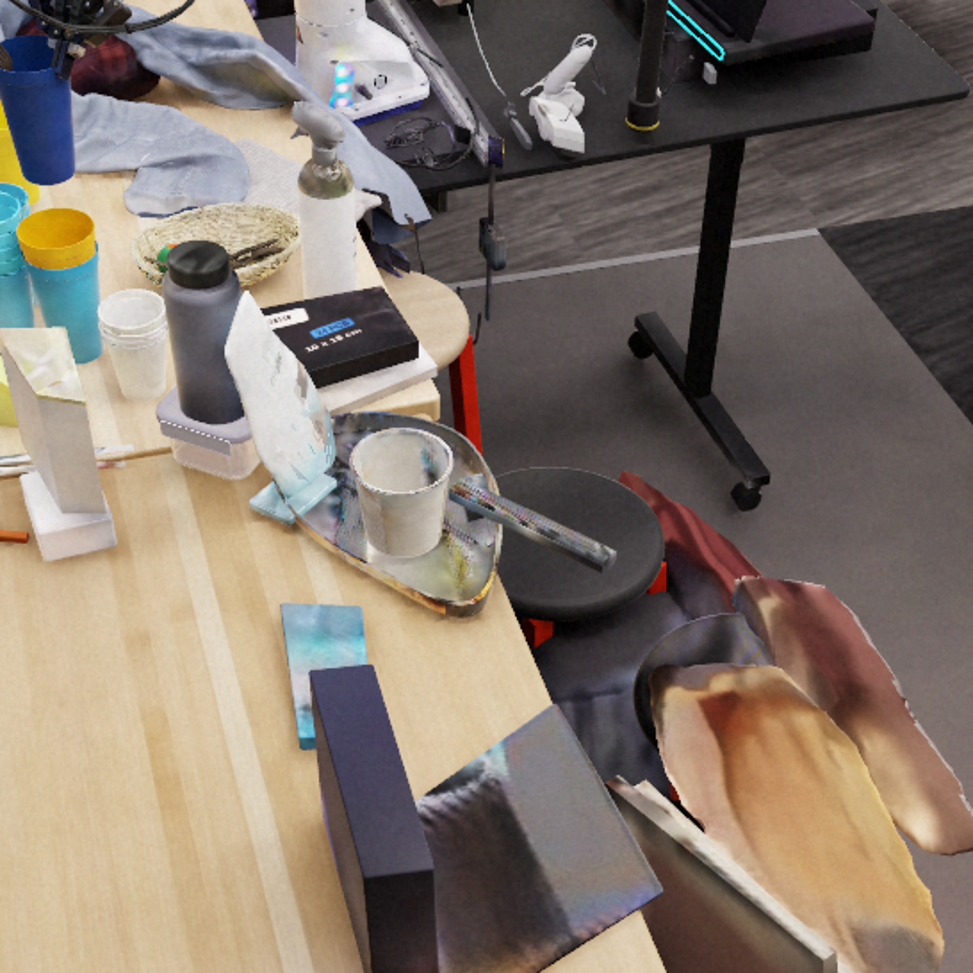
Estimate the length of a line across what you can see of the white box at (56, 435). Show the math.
True span ≈ 20.4 cm
Endpoints: (31, 327), (75, 512)
Apparent span = sqrt((75 - 31)^2 + (512 - 327)^2) = 190 px
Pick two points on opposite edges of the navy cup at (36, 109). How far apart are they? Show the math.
True span ≈ 7.7 cm
Endpoints: (6, 119), (70, 99)
Apparent span = sqrt((70 - 6)^2 + (119 - 99)^2) = 67 px
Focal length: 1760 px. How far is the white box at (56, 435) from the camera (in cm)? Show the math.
Distance from the camera = focal length * true span / apparent span = 1760 * 20.4 / 190 = 189.0 cm
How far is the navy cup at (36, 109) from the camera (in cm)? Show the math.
Distance from the camera = focal length * true span / apparent span = 1760 * 7.7 / 67 = 202.3 cm
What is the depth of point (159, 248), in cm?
239.3
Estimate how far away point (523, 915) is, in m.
1.640
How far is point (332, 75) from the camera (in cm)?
279.0
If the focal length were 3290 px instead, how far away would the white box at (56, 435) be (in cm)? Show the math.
Distance from the camera = focal length * true span / apparent span = 3290 * 20.4 / 190 = 353.2 cm
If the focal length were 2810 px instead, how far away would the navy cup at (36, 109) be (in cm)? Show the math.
Distance from the camera = focal length * true span / apparent span = 2810 * 7.7 / 67 = 322.9 cm
